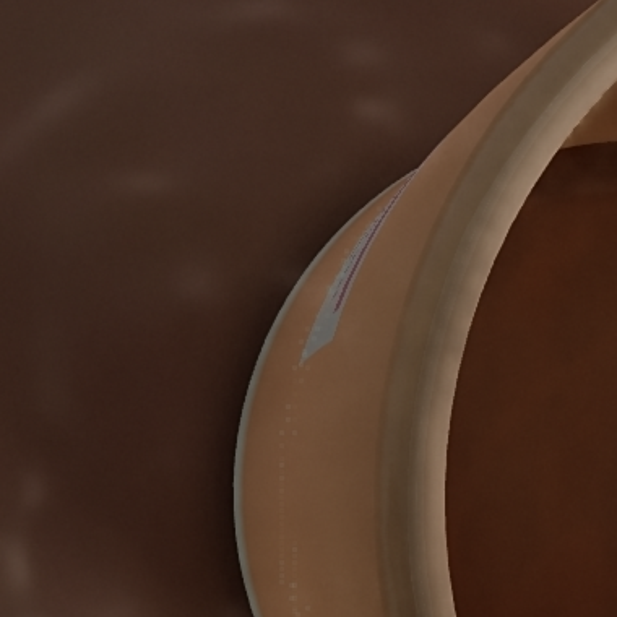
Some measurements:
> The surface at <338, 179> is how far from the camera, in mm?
around 187 mm
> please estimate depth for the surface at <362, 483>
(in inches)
around 3.4 in
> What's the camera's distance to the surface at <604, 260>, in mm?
around 181 mm
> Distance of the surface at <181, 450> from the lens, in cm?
around 18.1 cm
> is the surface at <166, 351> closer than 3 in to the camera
nope
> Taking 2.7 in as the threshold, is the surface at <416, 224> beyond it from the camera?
yep
